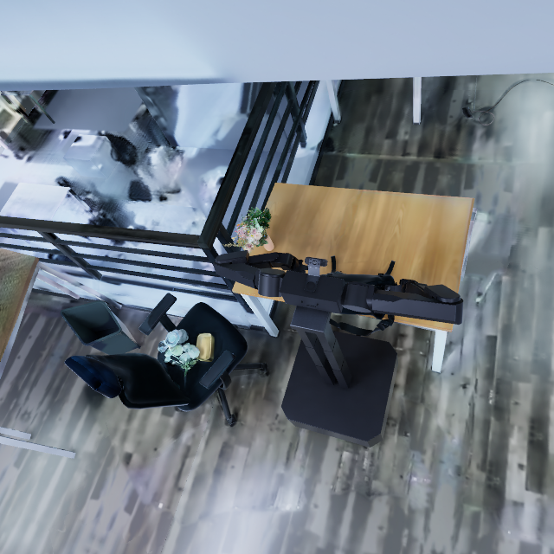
Q1. Okay, the grey bin located at column 116, row 339 versus the rectangular tub located at column 207, row 351: which one's closer to the camera?
A1. The nearer one is the rectangular tub.

Q2. Estimate how far from the lens the wooden table located at column 13, row 295 is.
A2. Roughly 3.06 meters.

Q3. Can you tell how far the swivel chair located at column 138, row 385 is from the camera?
A3. It's roughly 2.61 meters from the lens.

Q4. From where this photo was taken, how far away is the surface at column 22, row 302?
A4. The depth is 3.05 meters.

